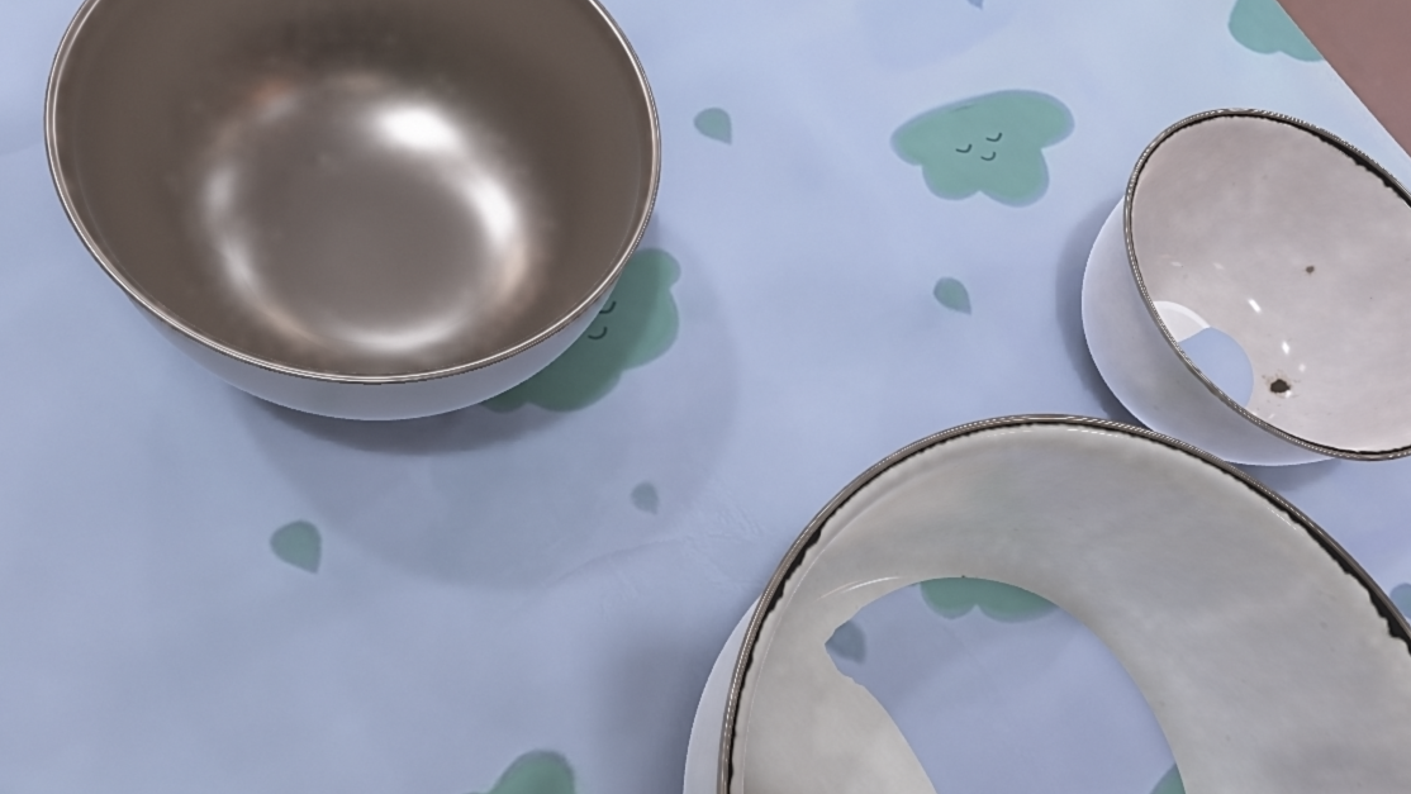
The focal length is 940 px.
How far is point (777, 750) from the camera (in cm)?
23.3
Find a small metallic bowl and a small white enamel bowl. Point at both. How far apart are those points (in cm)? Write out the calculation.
Small metallic bowl: at (357, 181), depth ≈ 25.8 cm
Small white enamel bowl: at (1274, 281), depth ≈ 29.9 cm
Offset across the image ≈ 28.2 cm
Depth offset = 29.9 − 25.8 = 4.1 cm
Total distance = √(offset across the image² + depth offset²) = √(28.2² + 4.1²) = 28.5 cm
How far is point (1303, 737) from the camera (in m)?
0.220
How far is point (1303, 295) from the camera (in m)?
0.295
